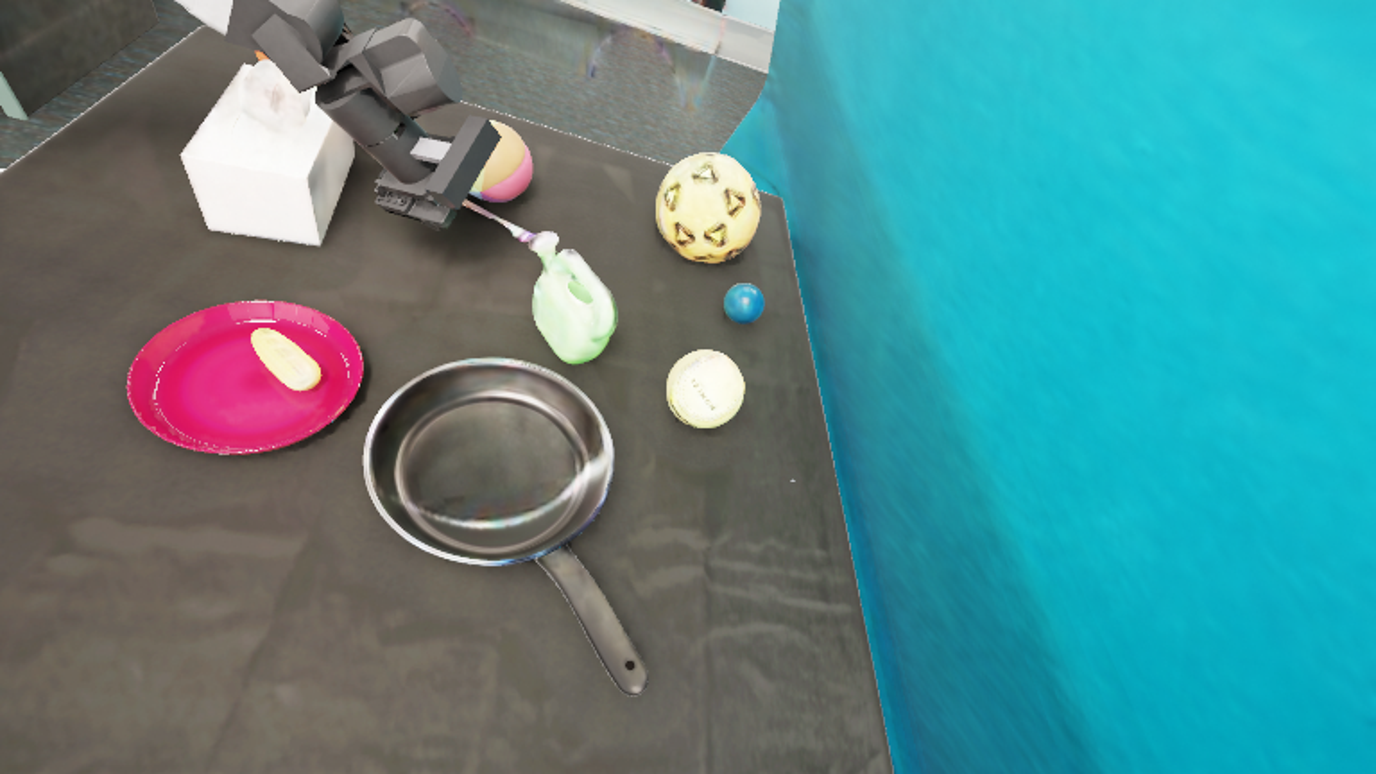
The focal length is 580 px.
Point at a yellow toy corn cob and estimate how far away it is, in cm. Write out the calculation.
Pixel: (287, 357)
Edges: (256, 329), (313, 386)
Size in pixels = √((313 − 256)² + (386 − 329)²) = 81 px
Actual size ≈ 8.3 cm
Depth = focal length × actual size / size in pixels = 580 × 8.3 / 81 = 59.4 cm
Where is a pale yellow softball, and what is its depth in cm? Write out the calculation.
Pixel: (690, 395)
Edges: (677, 417), (732, 362)
Size in pixels = √((732 − 677)² + (417 − 362)²) = 78 px
Actual size ≈ 9.2 cm
Depth = focal length × actual size / size in pixels = 580 × 9.2 / 78 = 68.4 cm
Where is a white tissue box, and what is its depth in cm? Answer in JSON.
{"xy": [278, 180], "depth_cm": 63.8}
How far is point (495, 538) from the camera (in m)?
0.563
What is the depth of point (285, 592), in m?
0.486
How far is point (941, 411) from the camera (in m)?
0.528
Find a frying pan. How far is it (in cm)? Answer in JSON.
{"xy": [502, 466], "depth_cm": 60.9}
